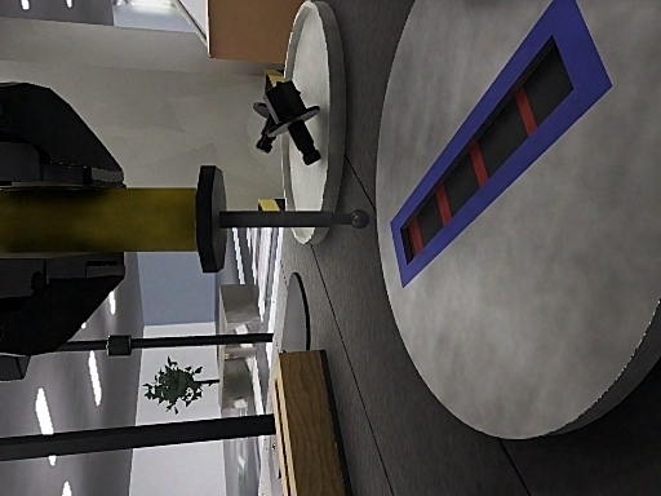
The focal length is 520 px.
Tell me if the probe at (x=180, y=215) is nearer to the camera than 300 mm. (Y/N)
Y
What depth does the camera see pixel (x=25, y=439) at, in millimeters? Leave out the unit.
400
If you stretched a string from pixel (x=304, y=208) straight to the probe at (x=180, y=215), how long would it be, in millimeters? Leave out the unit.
199
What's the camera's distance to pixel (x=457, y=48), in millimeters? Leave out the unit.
131
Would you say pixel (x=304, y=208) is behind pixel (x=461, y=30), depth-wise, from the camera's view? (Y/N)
Y
